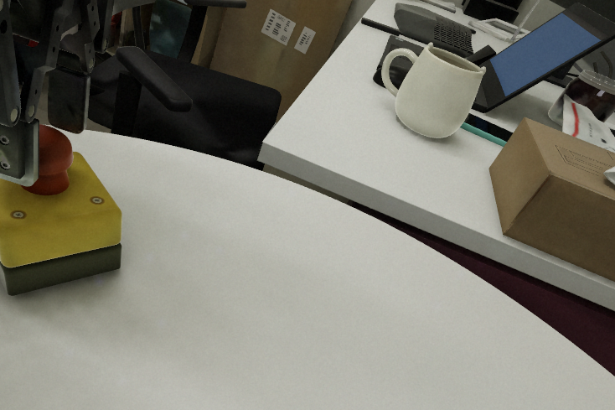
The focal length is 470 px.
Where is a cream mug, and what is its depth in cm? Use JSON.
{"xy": [431, 100], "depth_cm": 65.7}
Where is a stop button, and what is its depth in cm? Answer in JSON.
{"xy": [73, 246], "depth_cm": 28.6}
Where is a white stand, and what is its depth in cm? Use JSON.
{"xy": [501, 31], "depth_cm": 166.2}
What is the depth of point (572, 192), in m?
0.48
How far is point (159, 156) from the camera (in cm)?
45.1
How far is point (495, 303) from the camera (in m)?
0.42
